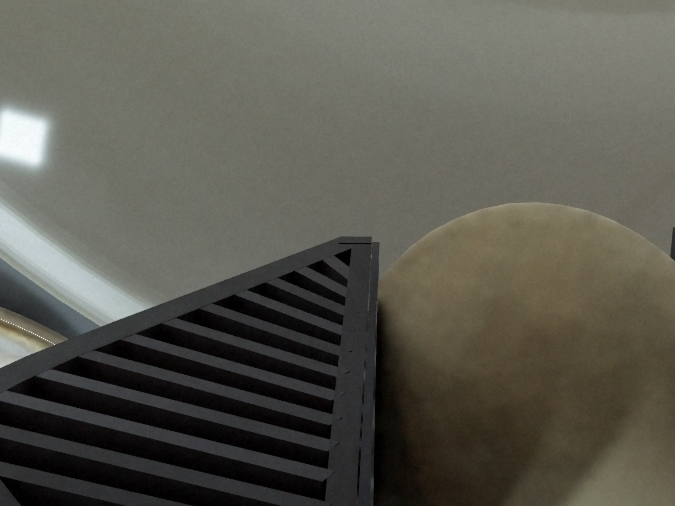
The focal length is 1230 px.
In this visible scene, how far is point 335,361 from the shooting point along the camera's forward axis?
0.071 m

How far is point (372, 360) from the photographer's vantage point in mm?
71

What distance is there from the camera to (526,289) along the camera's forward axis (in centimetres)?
7.5

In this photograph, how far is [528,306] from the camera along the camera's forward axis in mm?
75

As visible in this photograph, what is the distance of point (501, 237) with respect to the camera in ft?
0.258

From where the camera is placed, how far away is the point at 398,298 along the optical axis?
80 mm

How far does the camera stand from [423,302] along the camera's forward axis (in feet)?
0.256

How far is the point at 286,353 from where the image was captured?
7.1 centimetres

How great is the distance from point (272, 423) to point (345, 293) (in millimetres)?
20

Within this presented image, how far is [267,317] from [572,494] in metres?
0.022

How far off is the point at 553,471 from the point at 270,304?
0.021 meters

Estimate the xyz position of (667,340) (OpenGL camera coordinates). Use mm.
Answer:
(20, -5, -75)

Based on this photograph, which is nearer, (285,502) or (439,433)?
(285,502)

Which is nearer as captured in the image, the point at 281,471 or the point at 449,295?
the point at 281,471

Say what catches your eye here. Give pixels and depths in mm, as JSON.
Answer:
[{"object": "beige dough ball", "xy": [541, 326], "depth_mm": 74}]

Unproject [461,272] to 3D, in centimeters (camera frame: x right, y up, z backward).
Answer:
(0.8, -0.1, -7.8)

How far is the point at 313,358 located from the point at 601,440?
0.018 m
